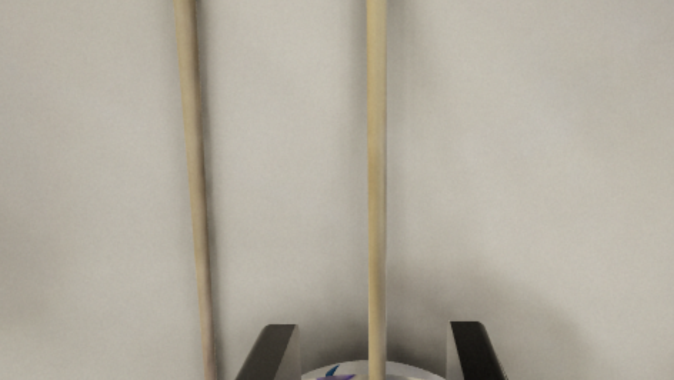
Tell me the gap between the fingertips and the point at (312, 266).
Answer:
0.074 m
